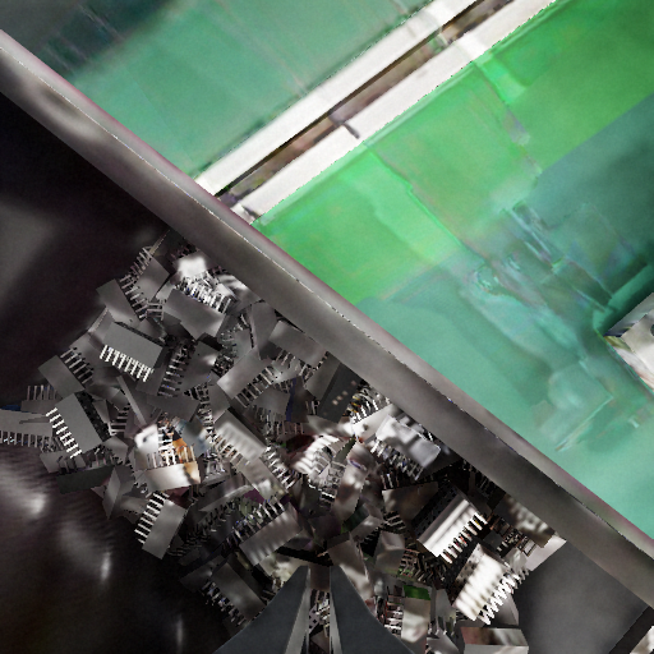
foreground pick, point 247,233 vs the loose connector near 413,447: Point 247,233
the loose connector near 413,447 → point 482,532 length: 43 mm
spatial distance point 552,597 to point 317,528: 87 mm
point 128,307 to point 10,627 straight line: 97 mm
